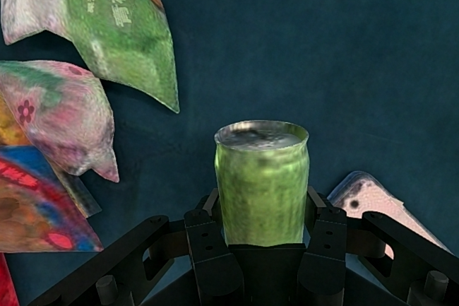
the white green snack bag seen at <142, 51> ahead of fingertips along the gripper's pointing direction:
0.048 meters.
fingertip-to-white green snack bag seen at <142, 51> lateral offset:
0.094 meters to the left.
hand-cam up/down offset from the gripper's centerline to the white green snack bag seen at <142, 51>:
0.106 meters up.
